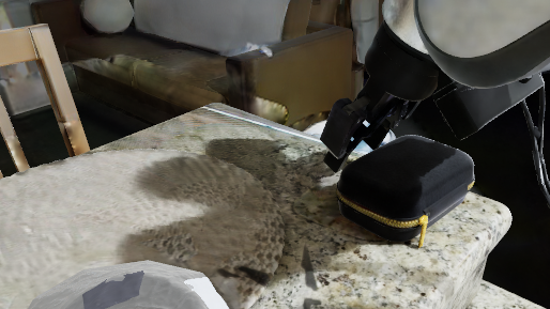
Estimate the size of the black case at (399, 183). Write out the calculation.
True span ≈ 11.5 cm
Edges: (353, 160), (452, 209)
Span in the image = √((452 − 353)² + (209 − 160)²) = 110 px
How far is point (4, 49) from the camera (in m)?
0.830
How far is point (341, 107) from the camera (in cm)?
45.2
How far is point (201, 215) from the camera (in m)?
0.517
